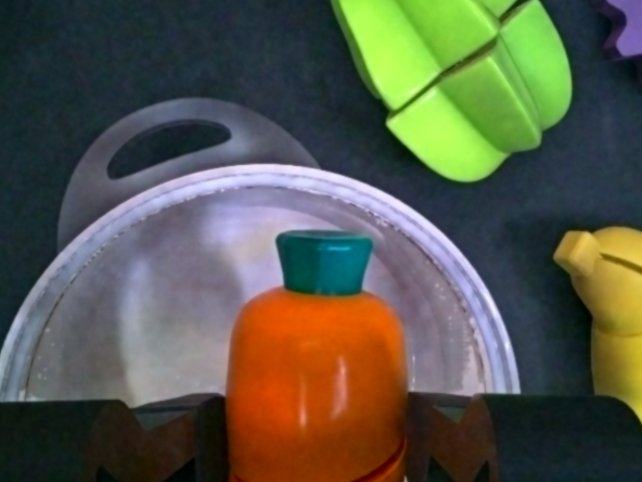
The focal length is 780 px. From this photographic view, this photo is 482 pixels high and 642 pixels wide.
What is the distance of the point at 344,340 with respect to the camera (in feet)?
0.47

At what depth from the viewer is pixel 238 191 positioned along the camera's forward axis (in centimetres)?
21.2

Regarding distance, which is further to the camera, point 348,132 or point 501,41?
point 348,132

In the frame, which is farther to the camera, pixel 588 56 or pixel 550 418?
pixel 588 56

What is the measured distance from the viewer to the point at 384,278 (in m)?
0.23

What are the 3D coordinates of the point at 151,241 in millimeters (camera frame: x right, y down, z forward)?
(-47, 0, 216)

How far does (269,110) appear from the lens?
22.2 centimetres

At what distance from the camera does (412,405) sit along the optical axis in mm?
155

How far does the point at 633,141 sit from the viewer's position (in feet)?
0.78

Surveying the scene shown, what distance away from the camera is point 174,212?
0.21 meters

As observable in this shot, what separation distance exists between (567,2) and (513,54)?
49 mm

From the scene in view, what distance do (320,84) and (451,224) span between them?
56 millimetres

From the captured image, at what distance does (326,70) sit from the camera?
22.3 centimetres

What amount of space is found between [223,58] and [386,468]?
0.12 metres

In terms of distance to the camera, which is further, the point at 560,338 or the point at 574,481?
the point at 560,338

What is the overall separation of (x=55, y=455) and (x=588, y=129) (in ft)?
0.61

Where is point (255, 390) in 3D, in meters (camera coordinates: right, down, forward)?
(-0.012, 0.028, 0.145)
